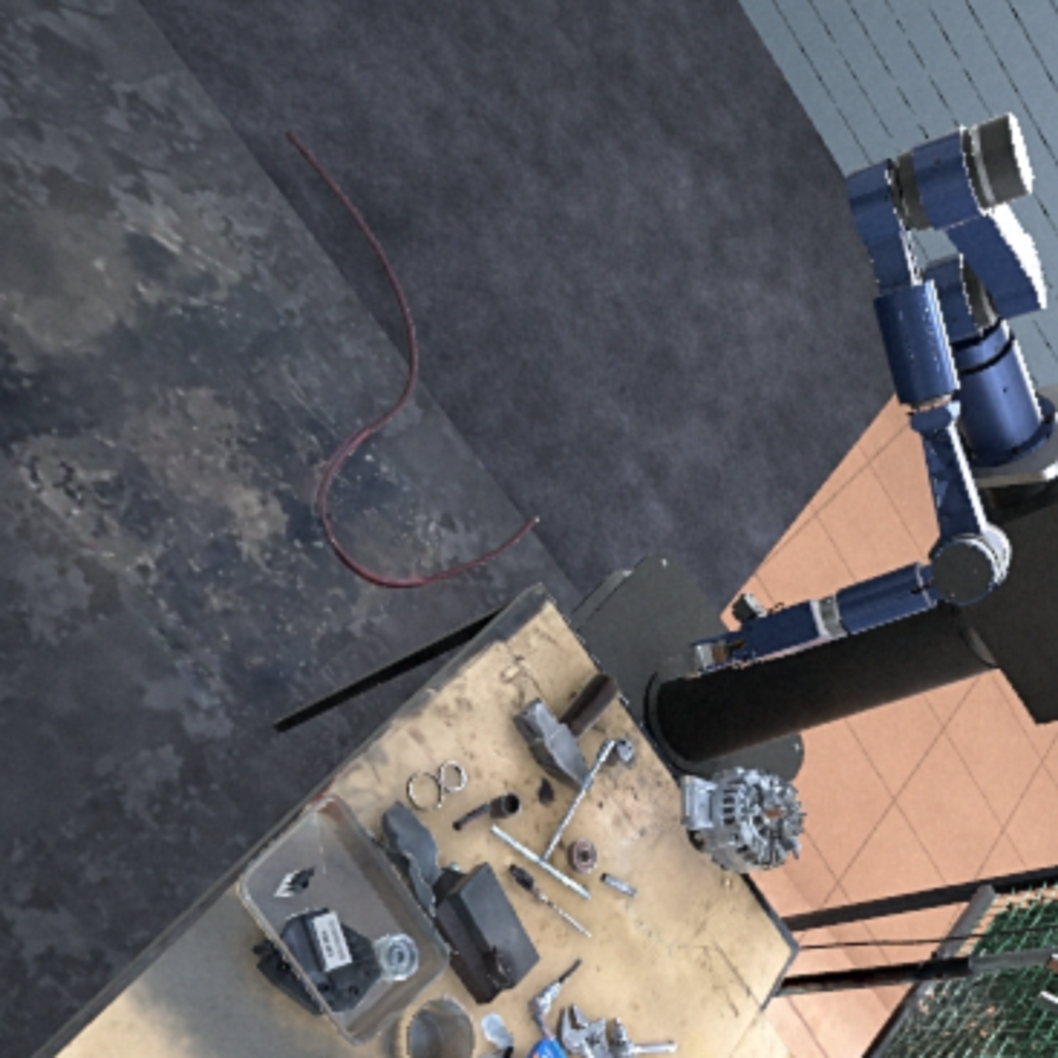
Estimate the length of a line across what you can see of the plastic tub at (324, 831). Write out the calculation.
Physical size ~ 22.0 cm
Edge pixels: (281, 833), (406, 1006)
Size in the image = sqrt((406 - 281)**2 + (1006 - 833)**2) = 213 px
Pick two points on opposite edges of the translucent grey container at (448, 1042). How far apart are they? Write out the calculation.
Physical size ~ 10.3 cm
Edge pixels: (374, 1056), (474, 1032)
Size in the image = sqrt((474 - 374)**2 + (1056 - 1032)**2) = 103 px
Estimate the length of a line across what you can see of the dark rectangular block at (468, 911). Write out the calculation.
Physical size ~ 15.0 cm
Edge pixels: (444, 868), (510, 988)
Size in the image = sqrt((510 - 444)**2 + (988 - 868)**2) = 137 px
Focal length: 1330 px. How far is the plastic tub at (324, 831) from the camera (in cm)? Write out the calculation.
Distance from the camera = focal length * physical size / size in the image = 1330 * 22.0 / 213 = 137.4 cm
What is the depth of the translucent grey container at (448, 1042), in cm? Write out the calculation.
Distance from the camera = focal length * physical size / size in the image = 1330 * 10.3 / 103 = 133.0 cm
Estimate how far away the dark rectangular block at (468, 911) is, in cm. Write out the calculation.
Distance from the camera = focal length * physical size / size in the image = 1330 * 15.0 / 137 = 145.6 cm
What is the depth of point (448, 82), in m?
2.841
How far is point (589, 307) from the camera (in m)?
2.966
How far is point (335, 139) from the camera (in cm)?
258.2
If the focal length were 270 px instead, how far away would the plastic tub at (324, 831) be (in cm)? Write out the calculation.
Distance from the camera = focal length * physical size / size in the image = 270 * 22.0 / 213 = 27.9 cm
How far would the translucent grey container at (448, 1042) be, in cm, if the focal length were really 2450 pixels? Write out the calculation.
Distance from the camera = focal length * physical size / size in the image = 2450 * 10.3 / 103 = 245.0 cm
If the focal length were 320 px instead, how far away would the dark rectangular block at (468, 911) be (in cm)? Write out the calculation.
Distance from the camera = focal length * physical size / size in the image = 320 * 15.0 / 137 = 35.0 cm
